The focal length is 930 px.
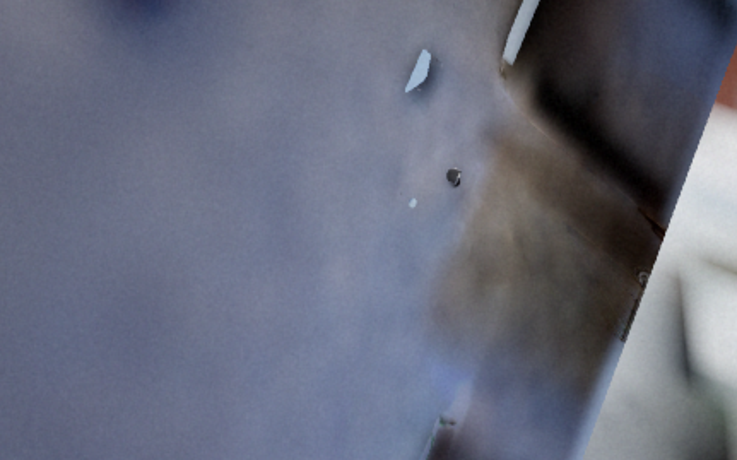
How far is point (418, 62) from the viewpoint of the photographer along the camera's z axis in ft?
7.544

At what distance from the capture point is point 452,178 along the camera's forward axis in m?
2.418

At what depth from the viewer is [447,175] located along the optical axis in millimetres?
2421

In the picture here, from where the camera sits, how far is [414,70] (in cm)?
229.6
